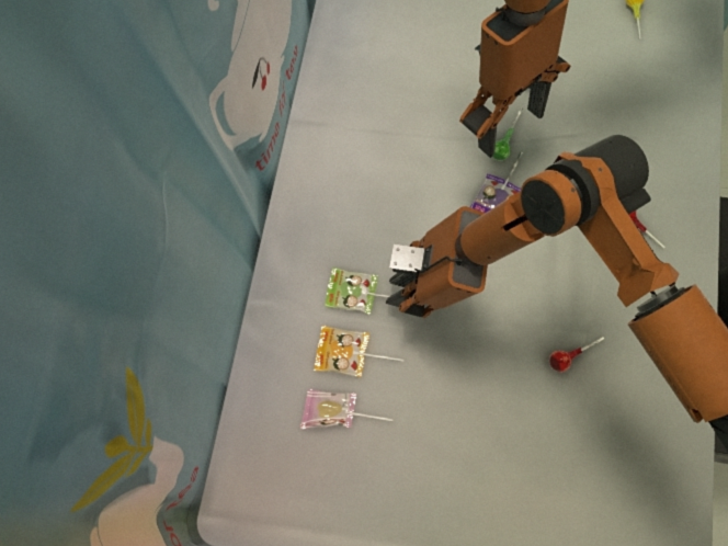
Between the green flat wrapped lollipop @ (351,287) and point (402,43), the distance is 38.3 centimetres.
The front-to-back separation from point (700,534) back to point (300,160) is 17.9 centimetres.
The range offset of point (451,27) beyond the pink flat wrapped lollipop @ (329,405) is 17.3 centimetres.
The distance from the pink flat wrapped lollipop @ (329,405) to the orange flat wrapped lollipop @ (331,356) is 5.9 centimetres.
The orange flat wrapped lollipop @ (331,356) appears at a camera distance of 84.0 centimetres.
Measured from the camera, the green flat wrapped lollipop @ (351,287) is 86.7 centimetres away.
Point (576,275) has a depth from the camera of 86.5 centimetres.
